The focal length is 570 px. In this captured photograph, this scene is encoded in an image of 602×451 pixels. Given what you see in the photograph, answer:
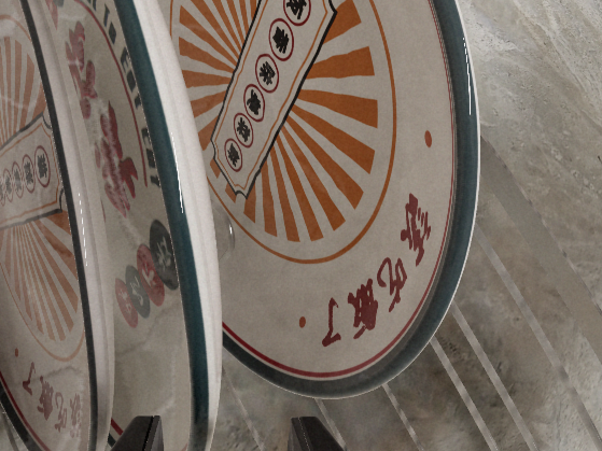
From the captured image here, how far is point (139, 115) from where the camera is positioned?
0.128m

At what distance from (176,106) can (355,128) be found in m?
0.082

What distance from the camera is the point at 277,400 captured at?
0.257m

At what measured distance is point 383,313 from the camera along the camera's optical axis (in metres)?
0.152

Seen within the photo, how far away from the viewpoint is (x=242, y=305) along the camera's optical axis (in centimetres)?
22.1

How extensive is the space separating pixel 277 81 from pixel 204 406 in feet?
0.361

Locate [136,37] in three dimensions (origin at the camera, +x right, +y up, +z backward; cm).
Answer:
(-2.3, 2.6, -7.3)

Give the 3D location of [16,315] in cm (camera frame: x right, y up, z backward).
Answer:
(-10.7, -3.9, -20.1)

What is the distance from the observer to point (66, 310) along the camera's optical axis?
0.502ft

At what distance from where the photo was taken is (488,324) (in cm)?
29.4

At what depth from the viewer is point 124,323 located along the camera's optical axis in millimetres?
187

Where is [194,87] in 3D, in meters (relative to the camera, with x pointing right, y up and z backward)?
(-0.042, 0.054, -0.218)

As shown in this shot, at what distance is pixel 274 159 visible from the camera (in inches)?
7.43

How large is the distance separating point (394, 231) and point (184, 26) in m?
0.122

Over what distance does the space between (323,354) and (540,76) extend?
0.291 meters

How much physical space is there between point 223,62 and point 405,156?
0.088 meters

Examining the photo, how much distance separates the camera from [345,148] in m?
0.159

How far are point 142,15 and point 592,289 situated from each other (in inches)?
12.70
